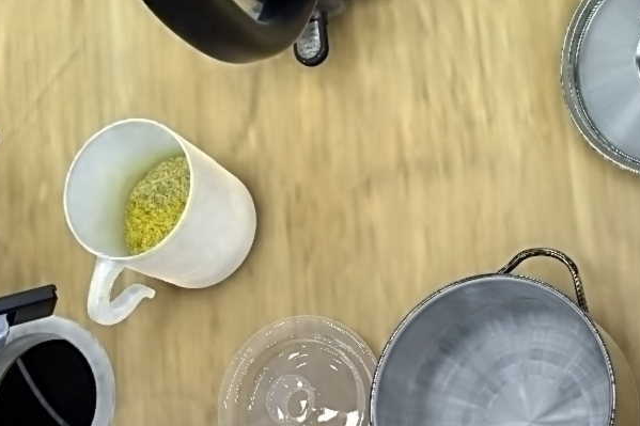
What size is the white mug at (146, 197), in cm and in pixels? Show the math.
Real size ≈ 9.5 cm
Endpoints: (116, 121), (182, 287)
Size in pixels = sqrt((182 - 116)^2 + (287 - 121)^2) = 179 px
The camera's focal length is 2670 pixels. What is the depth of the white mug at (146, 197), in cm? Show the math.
Depth = focal length * real size / size in pixels = 2670 * 9.5 / 179 = 141.7 cm
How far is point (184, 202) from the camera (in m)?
1.365
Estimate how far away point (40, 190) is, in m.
1.436
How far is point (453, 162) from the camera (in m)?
1.336
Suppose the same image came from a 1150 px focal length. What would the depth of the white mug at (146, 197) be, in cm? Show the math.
Depth = focal length * real size / size in pixels = 1150 * 9.5 / 179 = 61.0 cm
